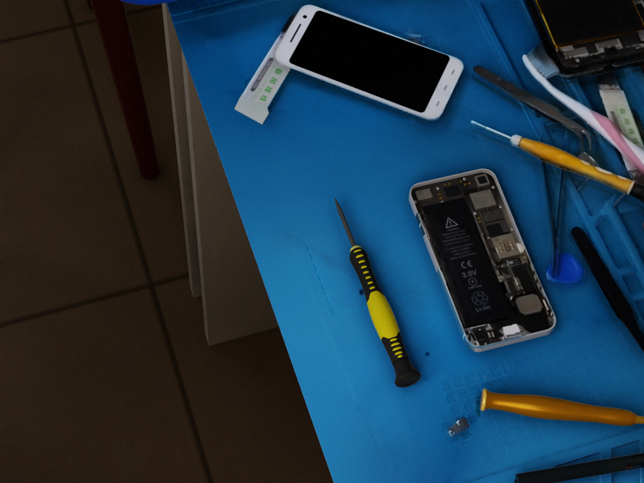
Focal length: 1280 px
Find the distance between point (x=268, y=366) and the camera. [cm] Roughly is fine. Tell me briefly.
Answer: 160cm.
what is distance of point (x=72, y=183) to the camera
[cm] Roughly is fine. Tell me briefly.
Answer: 173cm from the camera.
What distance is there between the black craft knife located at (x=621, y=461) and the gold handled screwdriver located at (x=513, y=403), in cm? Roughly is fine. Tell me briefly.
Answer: Close to 7cm.
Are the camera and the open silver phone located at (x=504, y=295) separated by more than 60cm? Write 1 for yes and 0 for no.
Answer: 1
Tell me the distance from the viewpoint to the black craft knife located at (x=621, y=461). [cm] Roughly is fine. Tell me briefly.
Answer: 74cm from the camera.
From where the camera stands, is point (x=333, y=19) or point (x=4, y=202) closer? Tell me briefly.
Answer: Point (x=333, y=19) is closest.
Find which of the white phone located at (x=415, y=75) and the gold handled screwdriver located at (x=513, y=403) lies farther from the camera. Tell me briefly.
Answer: The white phone is further.
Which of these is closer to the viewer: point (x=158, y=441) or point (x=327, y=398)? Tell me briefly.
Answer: Point (x=327, y=398).
